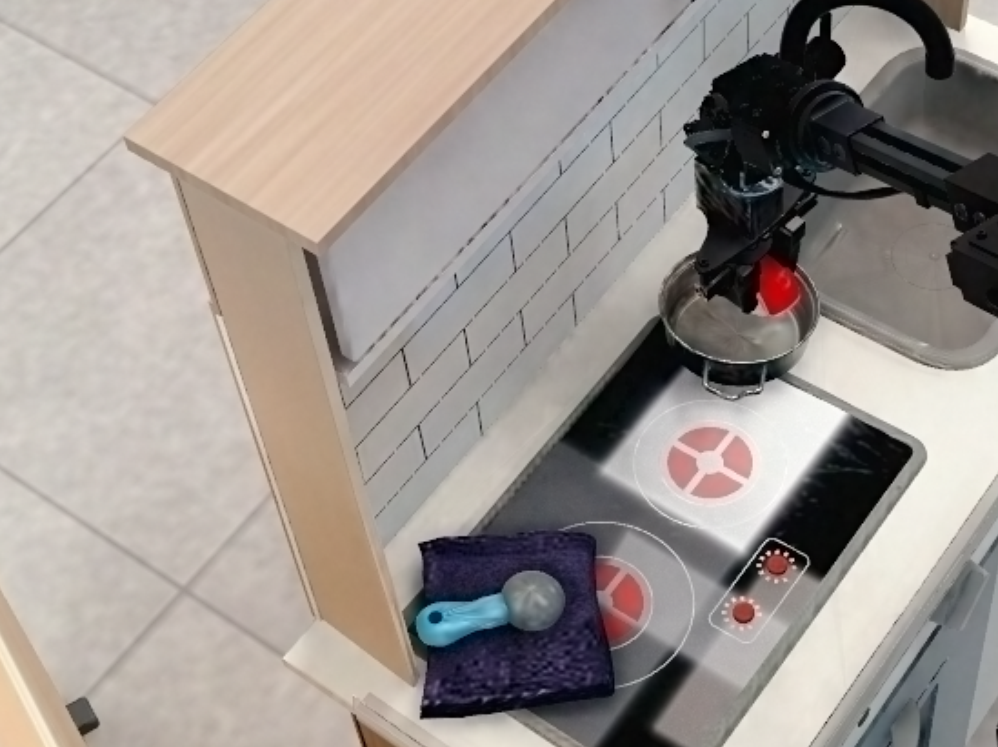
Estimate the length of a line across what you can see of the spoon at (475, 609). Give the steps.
Real size ≈ 8.4 cm
Opposite edges: (416, 619), (564, 595)
Size in pixels = √((564 − 416)² + (619 − 595)²) = 150 px
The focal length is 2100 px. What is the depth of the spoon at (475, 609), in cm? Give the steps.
Depth = focal length × real size / size in pixels = 2100 × 8.4 / 150 = 117.6 cm
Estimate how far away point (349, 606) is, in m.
1.152
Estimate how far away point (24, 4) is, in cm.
252.7
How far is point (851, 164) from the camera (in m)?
1.052
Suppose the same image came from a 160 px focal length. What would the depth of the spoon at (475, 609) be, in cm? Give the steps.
Depth = focal length × real size / size in pixels = 160 × 8.4 / 150 = 9.0 cm
